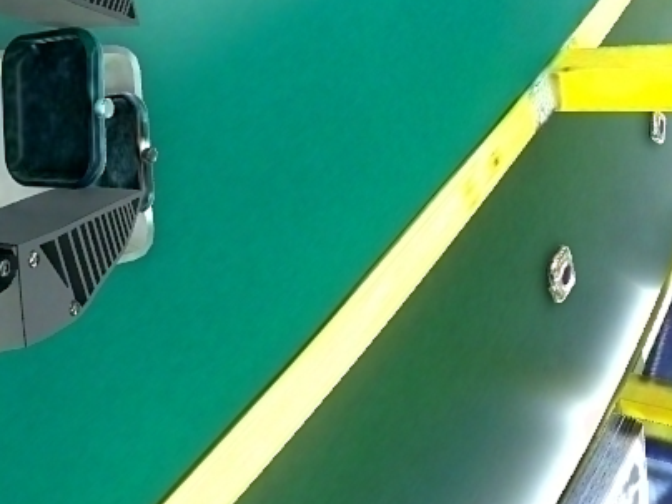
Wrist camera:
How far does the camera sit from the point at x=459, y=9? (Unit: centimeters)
41.7
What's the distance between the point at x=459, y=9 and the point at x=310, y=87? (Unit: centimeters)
15.1
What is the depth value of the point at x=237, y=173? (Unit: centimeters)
30.9
